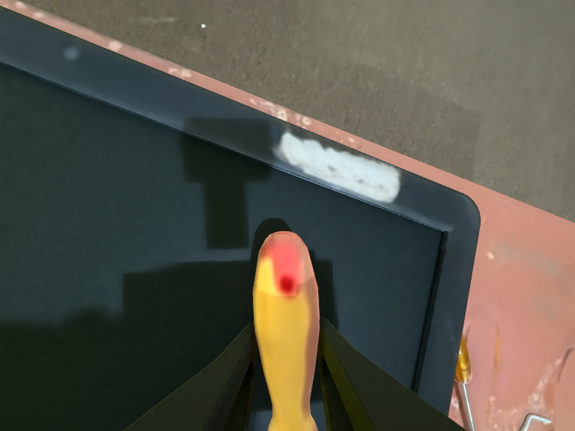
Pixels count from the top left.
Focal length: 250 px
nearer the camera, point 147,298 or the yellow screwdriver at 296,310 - The yellow screwdriver at 296,310.
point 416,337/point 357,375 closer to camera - Point 357,375.
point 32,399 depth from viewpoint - 107 millimeters.
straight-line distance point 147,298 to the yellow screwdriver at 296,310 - 77 millimeters.
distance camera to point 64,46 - 125 millimeters.
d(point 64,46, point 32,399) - 167 millimeters.
